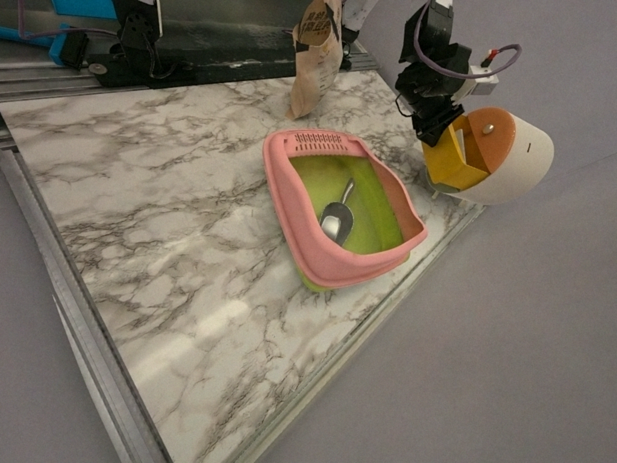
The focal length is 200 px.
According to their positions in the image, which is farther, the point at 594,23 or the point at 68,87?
the point at 594,23

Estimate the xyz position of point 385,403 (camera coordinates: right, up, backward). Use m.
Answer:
(0.104, -0.232, -0.268)

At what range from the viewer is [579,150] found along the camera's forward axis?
593mm

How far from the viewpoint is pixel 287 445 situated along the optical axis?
0.303 meters

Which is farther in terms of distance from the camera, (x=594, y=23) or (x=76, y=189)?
(x=594, y=23)

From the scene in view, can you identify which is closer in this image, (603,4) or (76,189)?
(76,189)

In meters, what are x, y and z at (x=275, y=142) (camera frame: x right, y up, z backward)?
(-0.067, 0.178, -0.397)

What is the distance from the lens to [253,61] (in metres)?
0.618

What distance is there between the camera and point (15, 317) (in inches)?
9.71

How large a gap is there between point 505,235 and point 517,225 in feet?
0.151

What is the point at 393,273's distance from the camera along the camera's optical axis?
20.02 inches

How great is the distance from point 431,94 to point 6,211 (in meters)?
0.764

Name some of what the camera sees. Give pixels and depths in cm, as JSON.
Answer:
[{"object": "blue brush", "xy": [61, 47], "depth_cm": 39.9}]

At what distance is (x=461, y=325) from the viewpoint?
0.313m

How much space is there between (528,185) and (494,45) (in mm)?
480

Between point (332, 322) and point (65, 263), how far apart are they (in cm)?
46.5

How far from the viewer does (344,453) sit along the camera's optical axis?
24.0 cm

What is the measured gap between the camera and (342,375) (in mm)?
378
